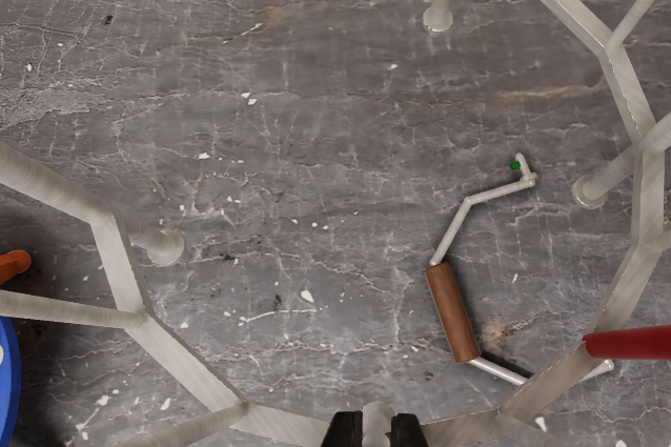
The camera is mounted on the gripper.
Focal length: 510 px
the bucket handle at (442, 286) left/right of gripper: Right.
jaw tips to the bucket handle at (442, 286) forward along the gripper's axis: 0.194 m.
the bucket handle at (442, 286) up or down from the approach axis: Down.
